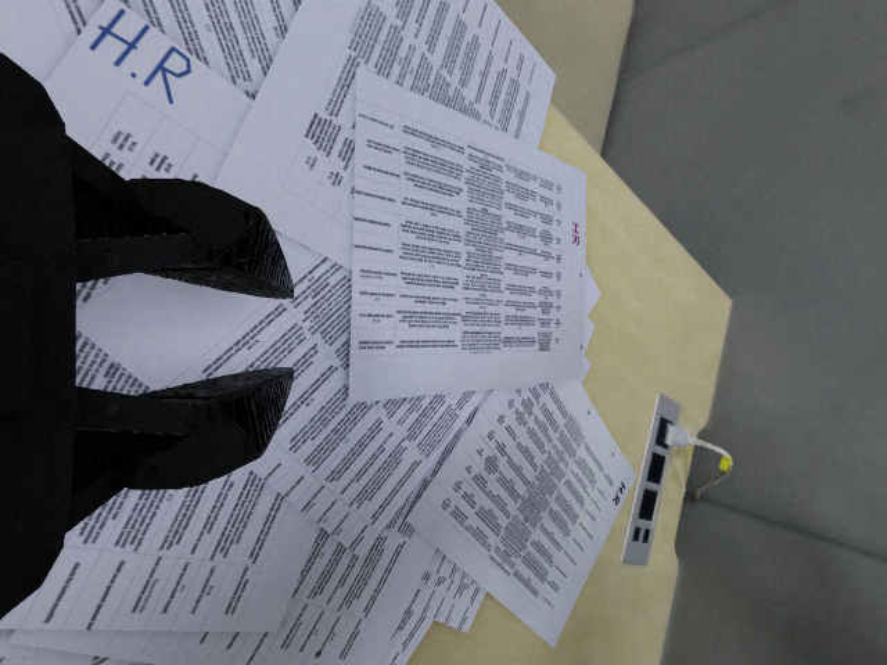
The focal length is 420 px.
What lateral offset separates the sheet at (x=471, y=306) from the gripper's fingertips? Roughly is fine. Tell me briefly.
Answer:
8 centimeters to the right, more or less.
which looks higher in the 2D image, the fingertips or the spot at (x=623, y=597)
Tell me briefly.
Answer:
In the 2D image, the fingertips appear higher than the spot at (x=623, y=597).
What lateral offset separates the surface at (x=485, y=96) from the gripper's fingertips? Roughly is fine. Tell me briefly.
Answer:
9 centimeters to the right, more or less.
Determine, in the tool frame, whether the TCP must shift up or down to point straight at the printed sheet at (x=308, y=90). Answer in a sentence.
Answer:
To aim directly at the printed sheet at (x=308, y=90), the end effector must shift, in its own frame, up.
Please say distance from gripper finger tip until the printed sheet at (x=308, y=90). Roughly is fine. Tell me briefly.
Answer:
About 15 centimeters straight-line.
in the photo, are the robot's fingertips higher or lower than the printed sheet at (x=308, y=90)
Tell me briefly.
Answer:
The robot's fingertips are lower in the photo.
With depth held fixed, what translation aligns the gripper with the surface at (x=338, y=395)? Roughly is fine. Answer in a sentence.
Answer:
Move the gripper 0 centimeters to the right and 4 centimeters down.
